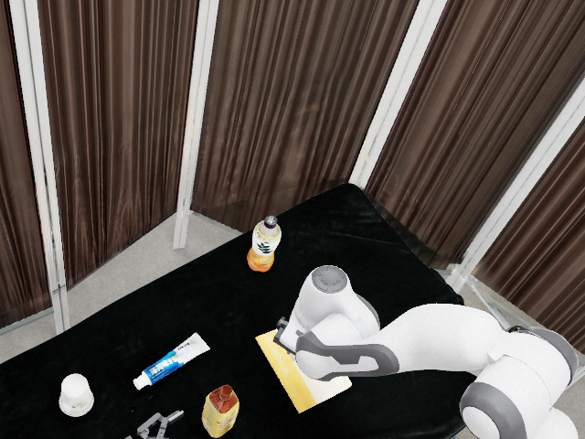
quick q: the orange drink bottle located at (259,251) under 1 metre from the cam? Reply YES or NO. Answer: NO
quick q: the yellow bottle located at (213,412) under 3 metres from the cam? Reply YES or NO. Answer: YES
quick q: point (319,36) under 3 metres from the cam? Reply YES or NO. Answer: YES
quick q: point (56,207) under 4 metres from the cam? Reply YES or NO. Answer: YES
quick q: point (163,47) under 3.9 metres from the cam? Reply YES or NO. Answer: YES
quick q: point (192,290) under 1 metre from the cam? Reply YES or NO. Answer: NO
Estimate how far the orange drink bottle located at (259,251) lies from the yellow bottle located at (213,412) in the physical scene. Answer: around 0.45 metres
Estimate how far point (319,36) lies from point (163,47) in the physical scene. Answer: around 0.39 metres
